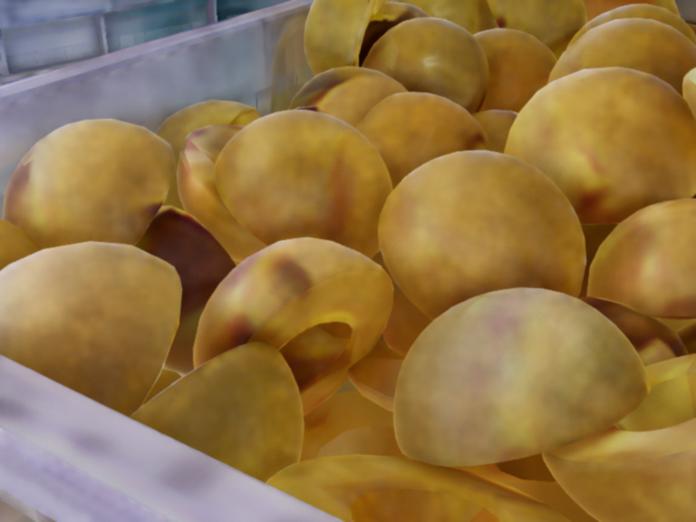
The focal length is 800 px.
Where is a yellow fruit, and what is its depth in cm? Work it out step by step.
Position in the image: (471, 378)
Edges: (393, 403), (631, 343)
Apparent size = sqrt((631 - 393)^2 + (403 - 343)^2) = 245 px
Physical size ≈ 5.8 cm
Distance = focal length * physical size / apparent size = 800 * 5.8 / 245 = 18.9 cm
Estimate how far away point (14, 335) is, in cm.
17.4
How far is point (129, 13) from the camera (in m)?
0.492
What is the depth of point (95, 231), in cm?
24.4
